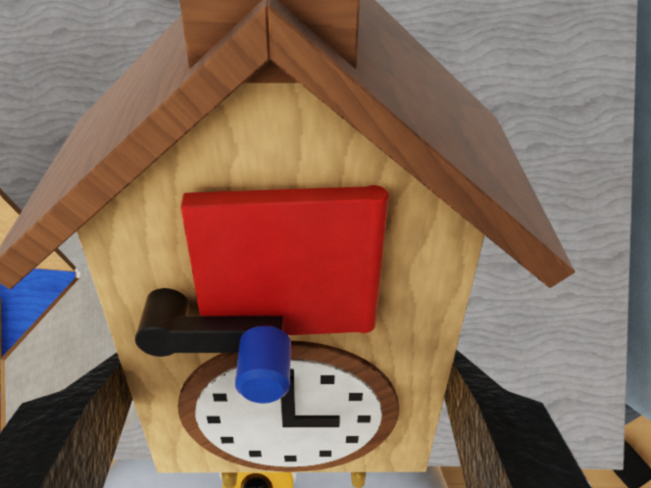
The distance of the clock at (290, 104) from pixel (94, 276) is about 2.0 in.
The estimated depth of the clock at (290, 104) from the camera is 3.3 in.
The photo places pixel (370, 214) at a depth of 3.6 in.
Between pixel (239, 33) and pixel (370, 214), the distance is 1.4 in.
